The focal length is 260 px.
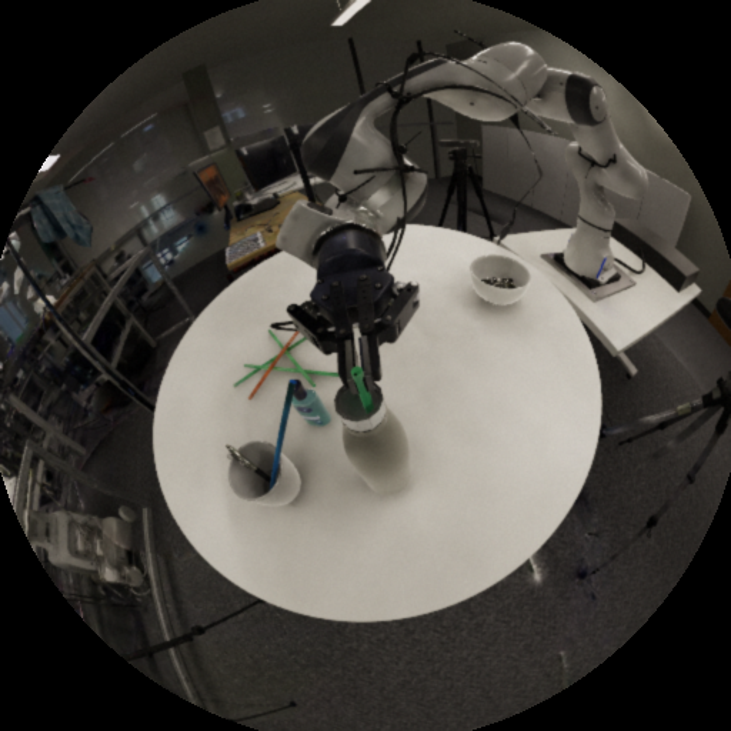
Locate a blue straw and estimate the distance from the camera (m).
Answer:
(273, 474), 0.334 m

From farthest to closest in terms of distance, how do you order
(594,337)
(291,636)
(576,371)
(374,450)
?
(594,337) > (291,636) > (576,371) > (374,450)

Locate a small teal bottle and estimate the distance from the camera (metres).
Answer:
(313,413), 0.421 metres

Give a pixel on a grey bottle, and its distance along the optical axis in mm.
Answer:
(389, 449), 227 mm

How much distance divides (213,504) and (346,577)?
11.08 inches

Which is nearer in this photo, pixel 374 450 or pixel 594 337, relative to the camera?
pixel 374 450

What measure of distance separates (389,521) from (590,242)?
837mm

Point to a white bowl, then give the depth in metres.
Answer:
[491, 267], 0.597 metres

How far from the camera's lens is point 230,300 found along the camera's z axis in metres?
0.817

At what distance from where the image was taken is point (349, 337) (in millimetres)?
204

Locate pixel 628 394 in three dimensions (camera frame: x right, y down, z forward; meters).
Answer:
(1.567, 0.174, 0.988)

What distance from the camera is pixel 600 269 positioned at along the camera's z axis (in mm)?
506

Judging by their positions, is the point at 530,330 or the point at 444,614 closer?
the point at 530,330

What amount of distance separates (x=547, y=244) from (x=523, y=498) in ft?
2.893

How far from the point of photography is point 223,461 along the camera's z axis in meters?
0.446

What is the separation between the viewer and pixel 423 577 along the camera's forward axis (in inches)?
11.00

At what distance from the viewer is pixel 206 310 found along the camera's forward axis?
820mm

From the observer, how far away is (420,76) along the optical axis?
17.0 centimetres

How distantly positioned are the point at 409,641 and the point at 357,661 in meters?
0.233

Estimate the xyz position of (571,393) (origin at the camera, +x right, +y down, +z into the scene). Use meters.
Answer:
(0.402, 0.054, 0.398)

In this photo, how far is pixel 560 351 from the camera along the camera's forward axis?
45.9 centimetres
